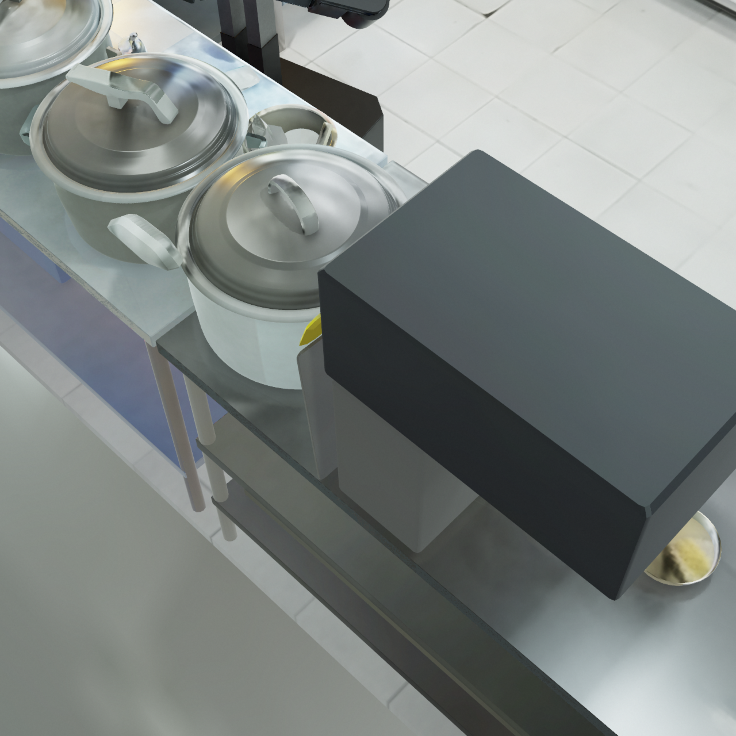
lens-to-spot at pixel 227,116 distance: 231 centimeters.
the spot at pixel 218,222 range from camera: 209 centimeters.
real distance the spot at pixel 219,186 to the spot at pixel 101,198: 24 centimeters.
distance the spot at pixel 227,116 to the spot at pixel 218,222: 33 centimeters.
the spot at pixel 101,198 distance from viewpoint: 221 centimeters.
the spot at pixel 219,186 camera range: 215 centimeters.
